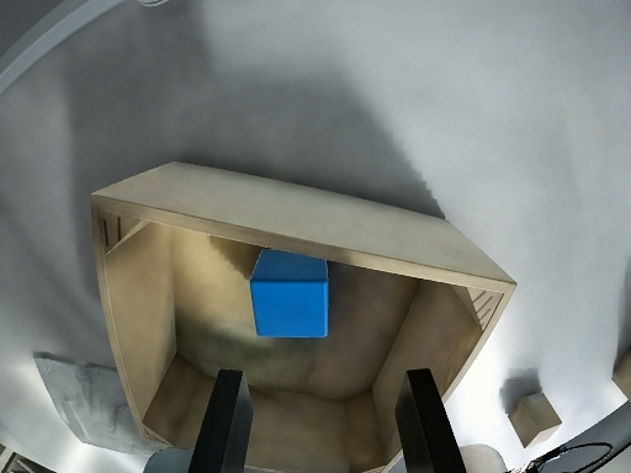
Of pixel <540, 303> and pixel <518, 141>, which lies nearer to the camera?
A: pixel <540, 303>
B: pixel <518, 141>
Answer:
B
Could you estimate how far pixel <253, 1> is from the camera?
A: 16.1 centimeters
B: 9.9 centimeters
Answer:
B
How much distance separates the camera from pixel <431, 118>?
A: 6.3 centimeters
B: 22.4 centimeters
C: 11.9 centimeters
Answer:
C
